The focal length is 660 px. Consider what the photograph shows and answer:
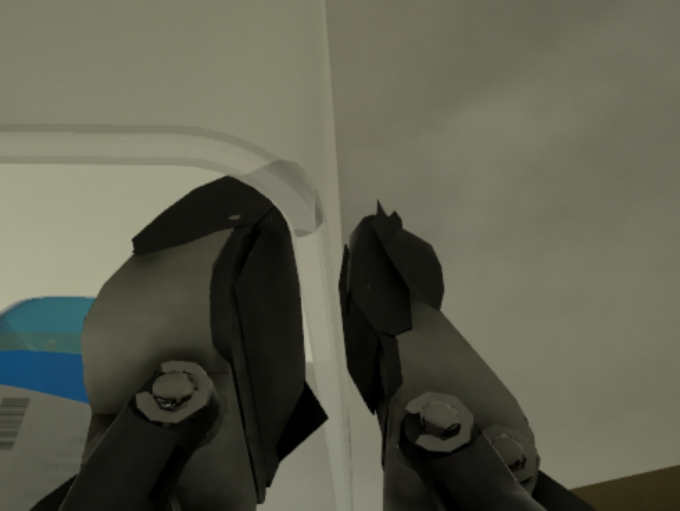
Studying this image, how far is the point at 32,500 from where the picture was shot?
20.0 cm

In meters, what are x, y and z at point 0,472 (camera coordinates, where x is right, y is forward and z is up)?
(-0.106, 0.206, -0.068)

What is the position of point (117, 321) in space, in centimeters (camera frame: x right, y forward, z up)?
(-2.8, 8.4, -0.8)

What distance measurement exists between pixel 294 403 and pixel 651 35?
0.391ft

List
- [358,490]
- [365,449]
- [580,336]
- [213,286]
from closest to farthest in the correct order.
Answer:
1. [213,286]
2. [580,336]
3. [365,449]
4. [358,490]

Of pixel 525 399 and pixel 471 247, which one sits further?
pixel 525 399

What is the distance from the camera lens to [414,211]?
0.209 m

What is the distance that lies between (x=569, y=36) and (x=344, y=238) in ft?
0.312

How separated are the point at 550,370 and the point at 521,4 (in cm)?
17.1

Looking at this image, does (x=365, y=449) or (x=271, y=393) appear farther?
(x=365, y=449)

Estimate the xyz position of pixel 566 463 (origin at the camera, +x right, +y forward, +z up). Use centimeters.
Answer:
(12.1, 35.2, -11.1)

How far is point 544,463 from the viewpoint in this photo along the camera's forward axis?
0.354 meters

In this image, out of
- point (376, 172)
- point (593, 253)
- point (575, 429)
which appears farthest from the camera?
point (575, 429)

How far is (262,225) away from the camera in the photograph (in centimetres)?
9.2

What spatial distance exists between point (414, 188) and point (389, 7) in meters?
0.060

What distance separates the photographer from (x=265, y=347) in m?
0.103

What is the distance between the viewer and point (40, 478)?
0.671 ft

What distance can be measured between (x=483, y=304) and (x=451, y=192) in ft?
0.201

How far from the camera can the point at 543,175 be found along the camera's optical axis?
0.194m

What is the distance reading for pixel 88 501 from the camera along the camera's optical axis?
0.067 metres

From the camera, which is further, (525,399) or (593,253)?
(525,399)

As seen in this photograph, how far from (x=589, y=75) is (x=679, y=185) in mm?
51

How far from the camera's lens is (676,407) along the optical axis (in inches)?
11.67
